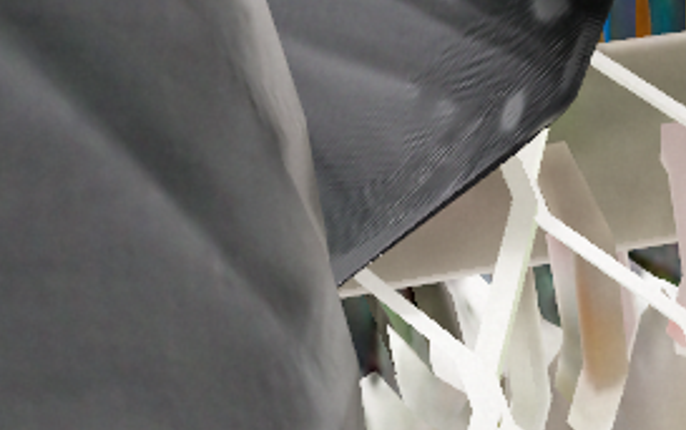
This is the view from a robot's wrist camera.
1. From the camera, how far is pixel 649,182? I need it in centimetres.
Around 25.2 centimetres.
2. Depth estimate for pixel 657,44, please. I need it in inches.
10.5 inches.
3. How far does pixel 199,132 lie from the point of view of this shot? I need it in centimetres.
About 10.2 centimetres.
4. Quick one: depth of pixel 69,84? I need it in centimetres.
Approximately 9.6 centimetres.
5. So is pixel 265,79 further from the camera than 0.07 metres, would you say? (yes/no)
yes
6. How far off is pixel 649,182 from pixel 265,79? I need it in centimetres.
The distance is about 14.7 centimetres.
